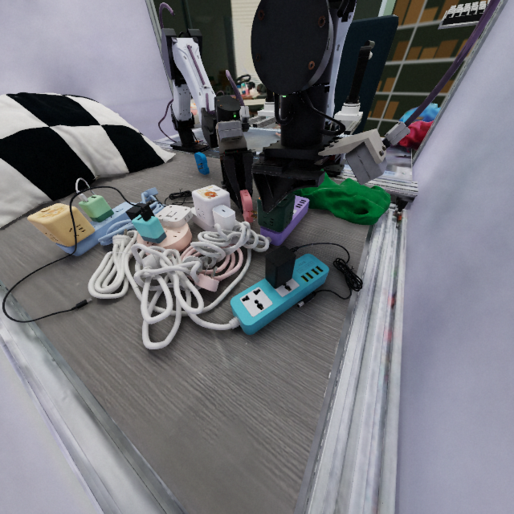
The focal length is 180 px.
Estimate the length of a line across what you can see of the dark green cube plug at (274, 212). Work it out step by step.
Actual size: about 7.1 cm
Endpoints: (257, 212), (293, 212)
Apparent size = 293 - 257 = 36 px
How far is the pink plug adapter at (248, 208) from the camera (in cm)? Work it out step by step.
Actual size: about 7.2 cm
Endpoints: (246, 189), (250, 222)
Apparent size = sqrt((250 - 246)^2 + (222 - 189)^2) = 33 px
Distance from the camera = focal length * actual size / apparent size = 180 * 7.2 / 33 = 39.3 cm
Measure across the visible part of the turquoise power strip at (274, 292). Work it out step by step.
Actual size: about 17.1 cm
Endpoints: (230, 324), (320, 260)
Apparent size = sqrt((320 - 230)^2 + (324 - 260)^2) = 110 px
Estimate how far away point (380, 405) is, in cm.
23.0
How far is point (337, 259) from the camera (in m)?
0.320
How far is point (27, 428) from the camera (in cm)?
18.2
